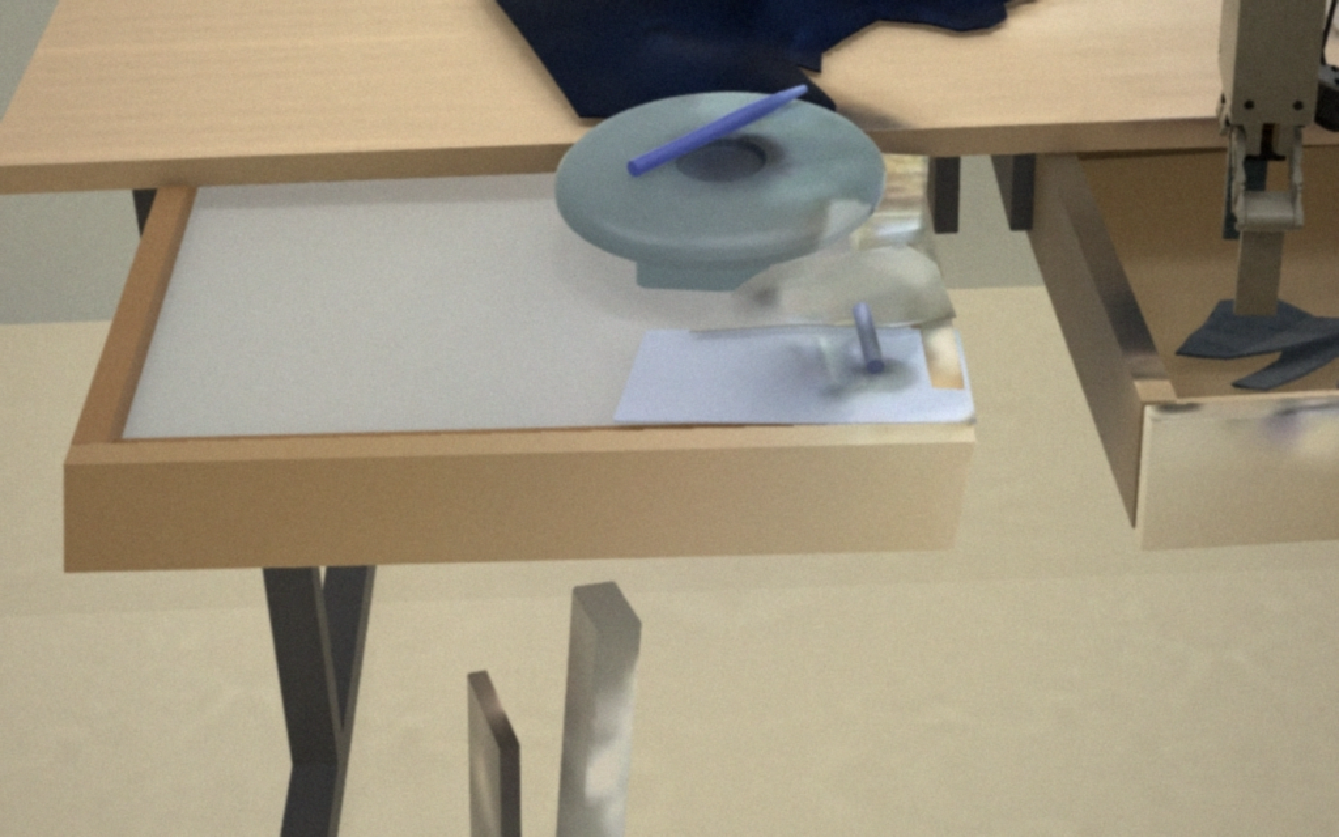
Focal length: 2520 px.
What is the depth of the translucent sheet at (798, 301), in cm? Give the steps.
Actual span ~ 12.3 cm
Opposite edges: (705, 316), (942, 279)
Apparent span = sqrt((942 - 705)**2 + (316 - 279)**2) = 240 px
Depth = focal length * actual span / apparent span = 2520 * 12.3 / 240 = 129.2 cm
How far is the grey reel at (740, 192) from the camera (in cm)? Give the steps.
Actual span ~ 16.9 cm
Opposite edges: (554, 183), (882, 199)
Apparent span = sqrt((882 - 554)**2 + (199 - 183)**2) = 328 px
Depth = focal length * actual span / apparent span = 2520 * 16.9 / 328 = 129.8 cm
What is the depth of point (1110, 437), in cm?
123.5
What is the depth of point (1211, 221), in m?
1.431
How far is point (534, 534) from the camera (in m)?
1.163
